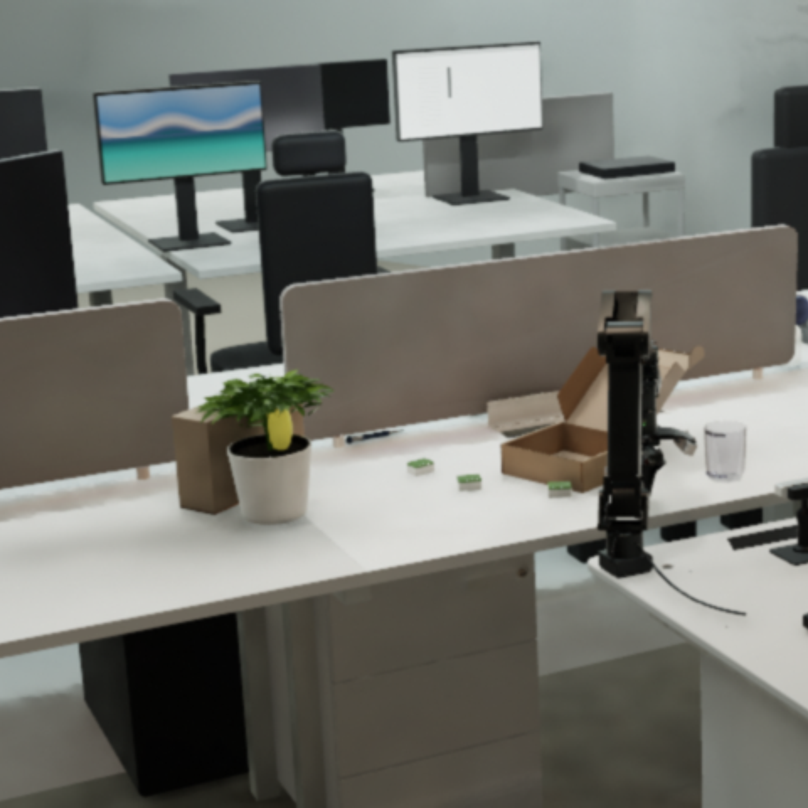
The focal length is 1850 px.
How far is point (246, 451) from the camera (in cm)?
332.5
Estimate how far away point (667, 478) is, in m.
3.512
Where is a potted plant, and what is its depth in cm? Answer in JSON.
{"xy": [266, 478], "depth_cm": 325.8}
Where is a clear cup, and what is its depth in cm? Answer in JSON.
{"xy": [733, 435], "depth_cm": 344.4}
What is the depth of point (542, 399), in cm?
391.1
